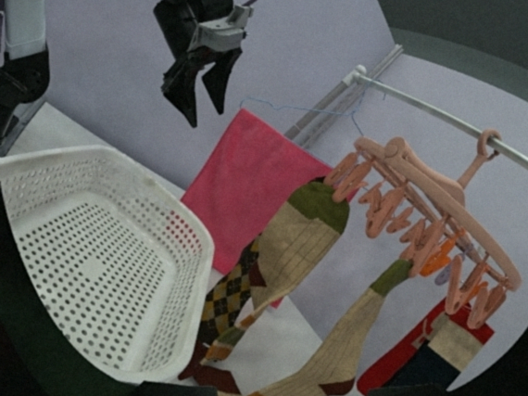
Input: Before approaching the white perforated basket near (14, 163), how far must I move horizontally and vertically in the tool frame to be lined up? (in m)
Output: 0.256 m left and 0.101 m up.
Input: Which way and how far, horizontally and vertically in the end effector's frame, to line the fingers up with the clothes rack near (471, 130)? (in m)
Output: 0.284 m right and 0.167 m up.
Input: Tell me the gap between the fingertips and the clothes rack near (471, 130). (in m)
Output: 0.445 m.
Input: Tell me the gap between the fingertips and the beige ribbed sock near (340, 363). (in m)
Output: 0.180 m.
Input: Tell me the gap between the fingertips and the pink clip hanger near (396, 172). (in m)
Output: 0.337 m.
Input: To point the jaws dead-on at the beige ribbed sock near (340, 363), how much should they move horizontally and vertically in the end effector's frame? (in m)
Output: 0.045 m right and 0.096 m down.
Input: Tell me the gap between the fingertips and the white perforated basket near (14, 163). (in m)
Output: 0.285 m.
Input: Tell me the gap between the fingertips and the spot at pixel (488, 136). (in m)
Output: 0.438 m.
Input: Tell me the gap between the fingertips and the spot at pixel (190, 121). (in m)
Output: 0.417 m.
